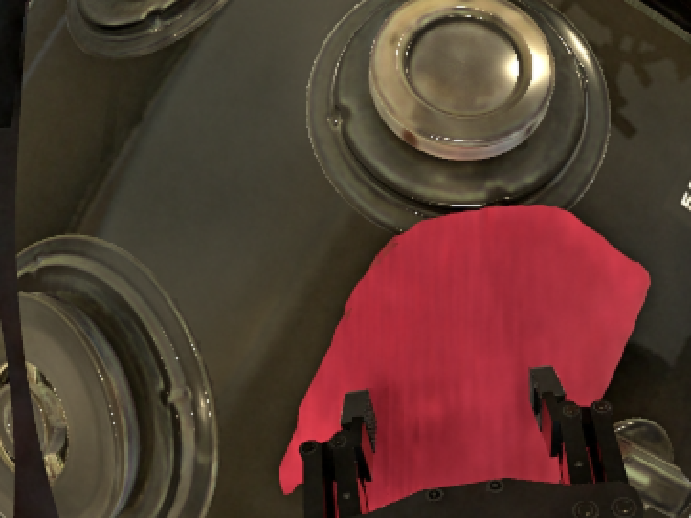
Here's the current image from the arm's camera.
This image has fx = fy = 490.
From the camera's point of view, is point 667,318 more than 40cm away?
No.
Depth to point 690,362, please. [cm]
18.8cm.
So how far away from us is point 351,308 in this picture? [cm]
21.4cm.
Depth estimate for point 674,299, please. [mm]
193mm.
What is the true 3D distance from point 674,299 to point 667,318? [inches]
0.4in.
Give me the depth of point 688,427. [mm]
185mm.
